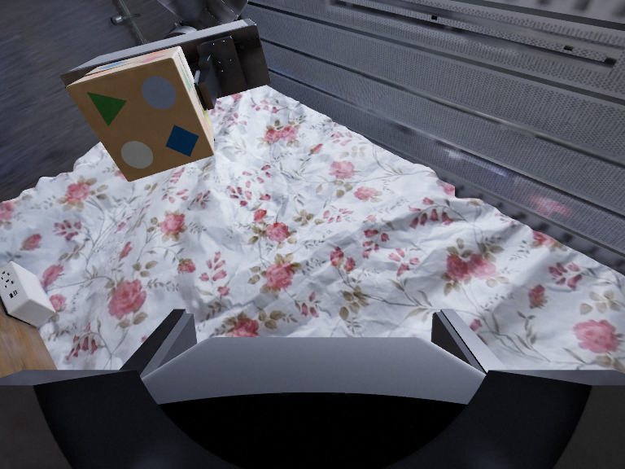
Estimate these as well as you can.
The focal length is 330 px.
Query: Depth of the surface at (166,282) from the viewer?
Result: 25.4 in
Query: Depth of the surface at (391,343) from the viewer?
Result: 1.1 in
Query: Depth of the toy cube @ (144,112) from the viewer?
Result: 6.3 in
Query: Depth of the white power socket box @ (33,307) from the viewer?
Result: 25.9 in
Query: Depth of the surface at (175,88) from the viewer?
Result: 6.2 in
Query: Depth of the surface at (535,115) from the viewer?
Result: 47.5 in
